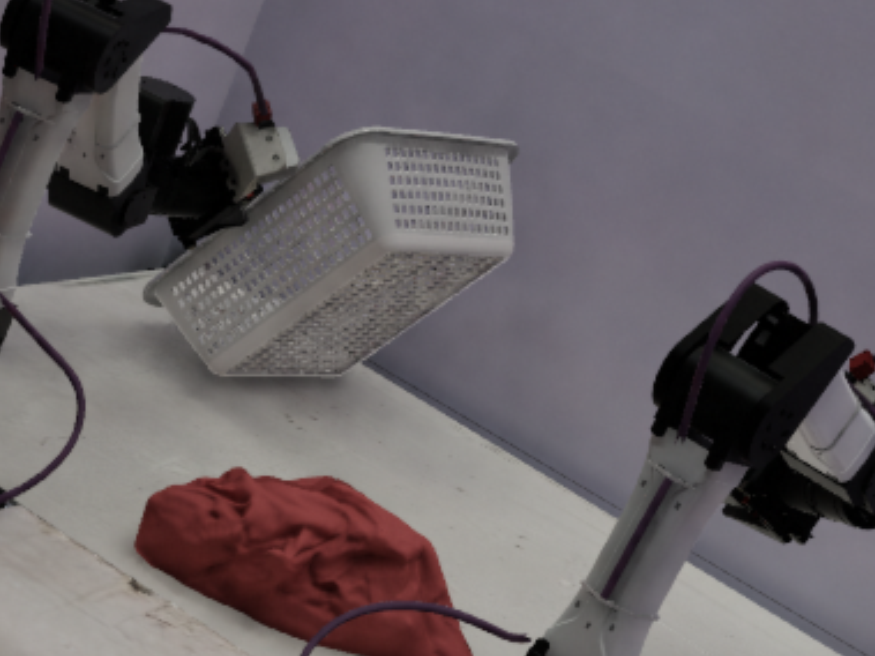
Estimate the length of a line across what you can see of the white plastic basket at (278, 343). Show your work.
Actual size ≈ 37.8 cm
Opposite edges: (198, 354), (503, 141)
Size in the image = √((503 - 198)² + (354 - 141)²) = 372 px
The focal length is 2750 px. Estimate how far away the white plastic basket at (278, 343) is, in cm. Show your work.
Depth = focal length · actual size / size in the image = 2750 · 37.8 / 372 = 279.4 cm
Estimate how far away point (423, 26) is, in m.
2.919
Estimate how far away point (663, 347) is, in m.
2.818
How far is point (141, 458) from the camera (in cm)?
249.6
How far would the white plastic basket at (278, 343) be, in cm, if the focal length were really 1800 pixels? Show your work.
Depth = focal length · actual size / size in the image = 1800 · 37.8 / 372 = 182.9 cm
